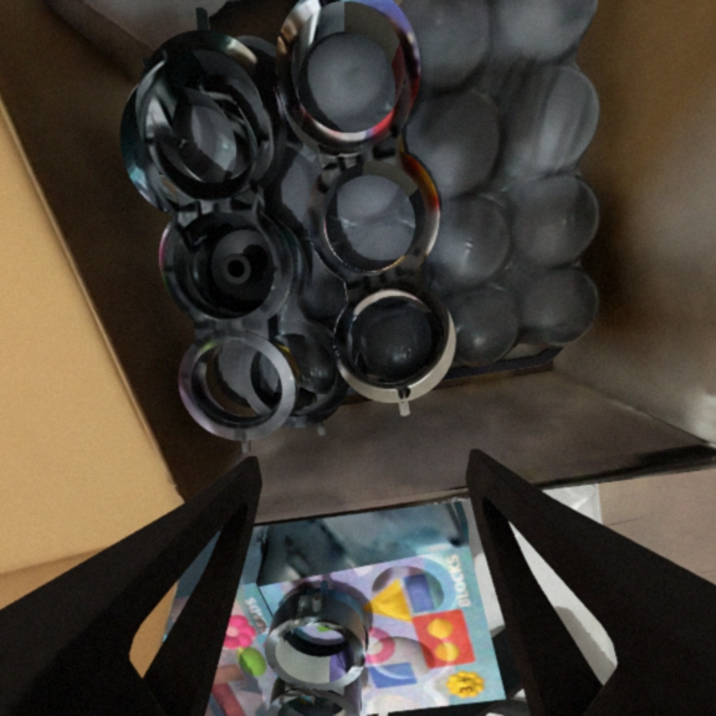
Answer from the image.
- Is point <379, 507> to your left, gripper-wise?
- no
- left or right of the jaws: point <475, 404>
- right
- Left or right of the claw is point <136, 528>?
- left
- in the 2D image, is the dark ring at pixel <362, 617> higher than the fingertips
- no
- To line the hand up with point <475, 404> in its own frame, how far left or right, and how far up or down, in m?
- 0.086 m right; 0.048 m down
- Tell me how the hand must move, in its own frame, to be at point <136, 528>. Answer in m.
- 0.115 m left; 0.067 m down; 0.020 m forward
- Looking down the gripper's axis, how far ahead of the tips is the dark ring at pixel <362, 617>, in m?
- 0.021 m
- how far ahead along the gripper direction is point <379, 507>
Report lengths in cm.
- 2.5 cm
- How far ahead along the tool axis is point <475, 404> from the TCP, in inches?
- 4.5 in
